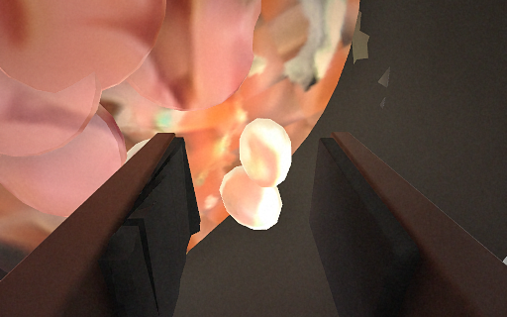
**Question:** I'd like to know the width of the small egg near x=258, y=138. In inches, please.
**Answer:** 0.7 inches.

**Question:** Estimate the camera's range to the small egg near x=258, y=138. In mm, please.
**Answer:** 91 millimeters.

